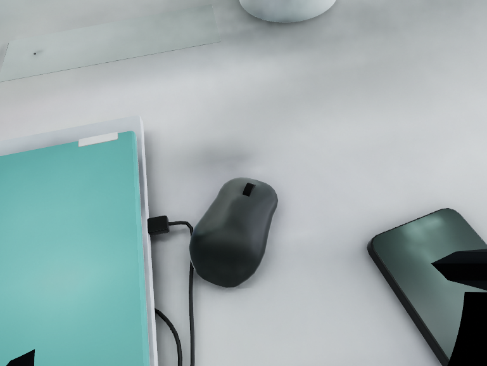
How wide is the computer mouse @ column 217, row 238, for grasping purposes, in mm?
It's about 54 mm across.

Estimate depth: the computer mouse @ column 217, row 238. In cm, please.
I'd say 21.3 cm.

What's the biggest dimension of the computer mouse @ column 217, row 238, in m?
It's 0.095 m long.

